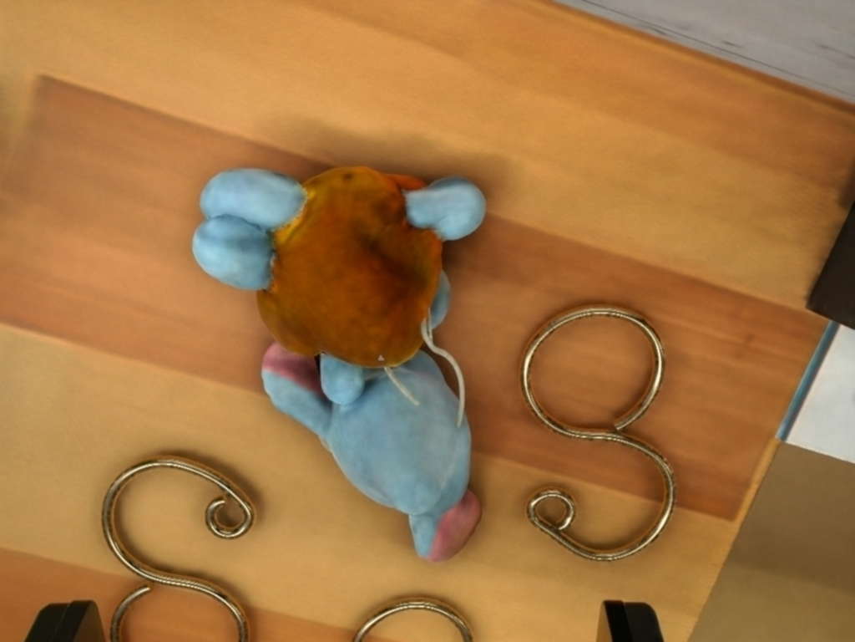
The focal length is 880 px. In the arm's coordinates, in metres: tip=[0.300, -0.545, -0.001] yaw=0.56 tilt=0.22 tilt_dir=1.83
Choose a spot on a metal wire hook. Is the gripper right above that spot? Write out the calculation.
Metal wire hook: at (535, 408)
Going straight down, the gripper lands at: (358, 464)
Gap right in the image ~ 0.045 m
Gap up in the image ~ -0.001 m
Image right, in the arm's axes = (cos(yaw), sin(yaw)) = (cos(0.56), sin(0.56)) = (0.847, 0.531)
Image up, in the arm's axes = (-sin(yaw), cos(yaw)) = (-0.531, 0.847)
Move = gap right * image right + gap up * image up = 0.045 * (0.847, 0.531) + (-0.001) * (-0.531, 0.847) = (0.039, 0.023) m
New position = tip + move = (0.300, -0.545) + (0.039, 0.023) = (0.339, -0.522) m
Distance to move = sqrt(0.039**2 + 0.023**2) = 0.045 m
Lined up (within 0.02 m)? 0.045 >= 0.02, so no
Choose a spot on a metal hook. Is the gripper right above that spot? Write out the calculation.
Metal hook: at (215, 529)
Going straight down, the gripper lands at: (358, 464)
Gap right in the image ~ -0.037 m
Gap up in the image ~ -0.032 m
Image right, in the arm's axes = (cos(yaw), sin(yaw)) = (cos(0.56), sin(0.56)) = (0.847, 0.531)
Image up, in the arm's axes = (-sin(yaw), cos(yaw)) = (-0.531, 0.847)
Move = gap right * image right + gap up * image up = -0.037 * (0.847, 0.531) + (-0.032) * (-0.531, 0.847) = (-0.014, -0.047) m
New position = tip + move = (0.300, -0.545) + (-0.014, -0.047) = (0.286, -0.592) m
Distance to move = sqrt((-0.014)**2 + (-0.047)**2) = 0.049 m
Lined up (within 0.02 m)? 0.049 >= 0.02, so no
